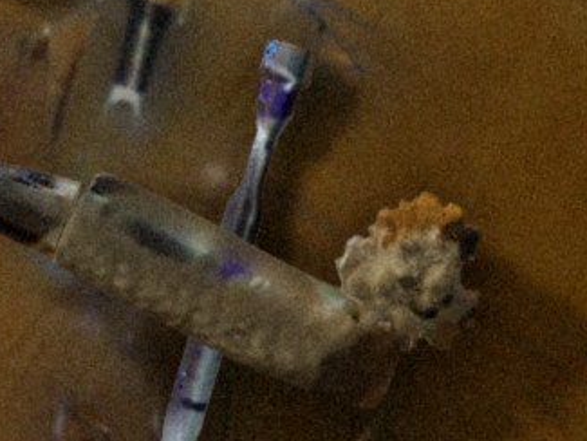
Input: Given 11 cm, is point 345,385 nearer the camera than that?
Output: no
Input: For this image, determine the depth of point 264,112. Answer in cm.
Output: 19.8 cm
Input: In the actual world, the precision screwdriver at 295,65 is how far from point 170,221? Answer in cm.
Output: 4.0 cm
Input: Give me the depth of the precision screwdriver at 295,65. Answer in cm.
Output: 19.6 cm
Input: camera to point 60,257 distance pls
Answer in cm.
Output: 18.4 cm
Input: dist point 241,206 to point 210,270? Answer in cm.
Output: 2.1 cm
